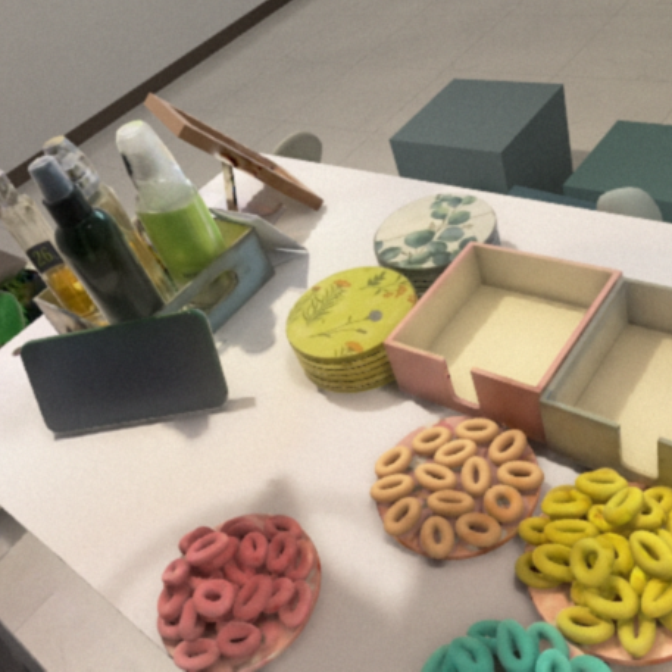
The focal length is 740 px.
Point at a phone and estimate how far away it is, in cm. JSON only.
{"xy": [111, 385], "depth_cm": 57.1}
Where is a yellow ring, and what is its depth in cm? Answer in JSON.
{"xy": [616, 506], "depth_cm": 38.5}
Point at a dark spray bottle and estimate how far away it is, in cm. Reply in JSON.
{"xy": [80, 222], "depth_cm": 54.0}
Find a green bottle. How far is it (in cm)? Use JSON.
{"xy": [183, 241], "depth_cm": 61.4}
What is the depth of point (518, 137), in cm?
219.4
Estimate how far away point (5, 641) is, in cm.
44.4
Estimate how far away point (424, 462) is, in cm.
46.8
